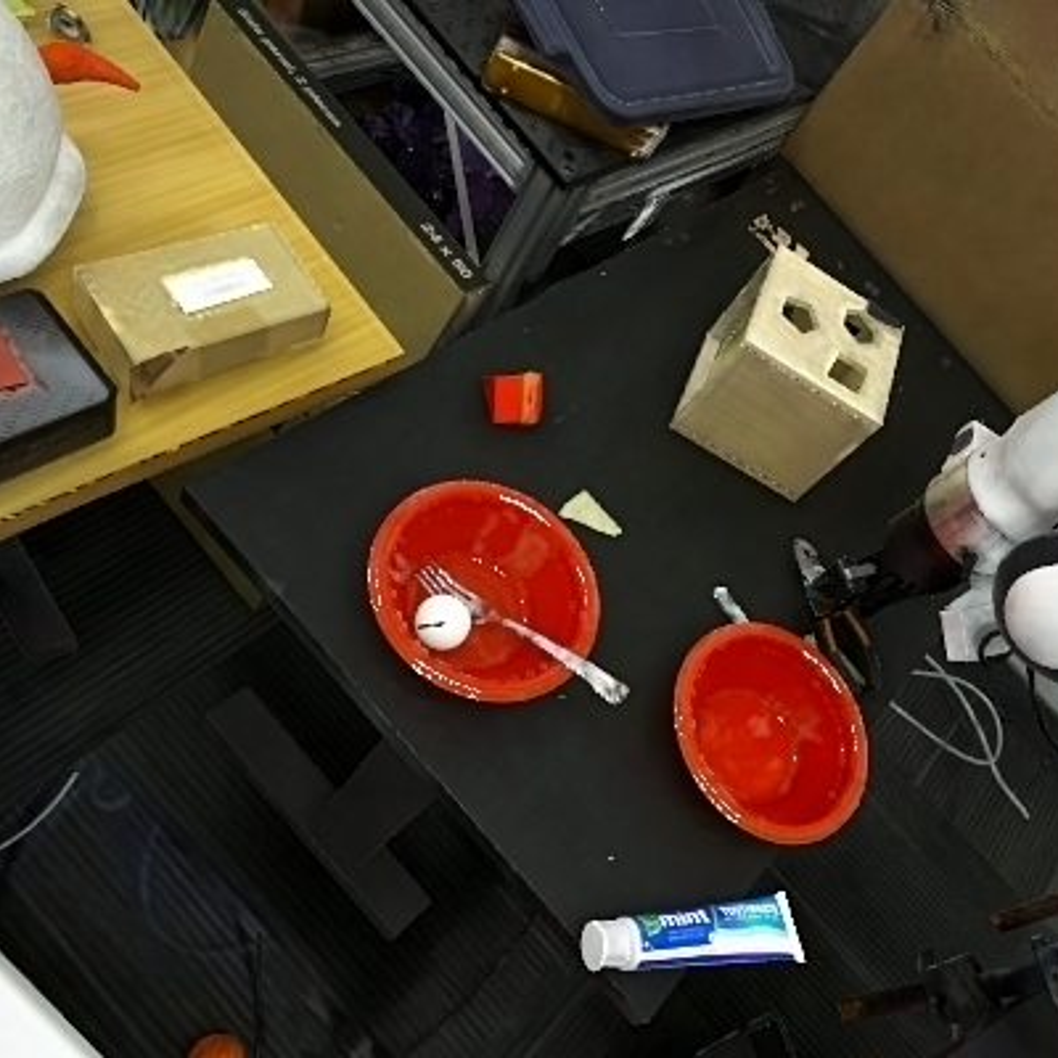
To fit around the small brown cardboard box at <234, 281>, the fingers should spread 10 cm.
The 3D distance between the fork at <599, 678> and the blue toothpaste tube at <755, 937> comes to 22 cm.
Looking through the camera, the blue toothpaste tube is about 75 cm away.
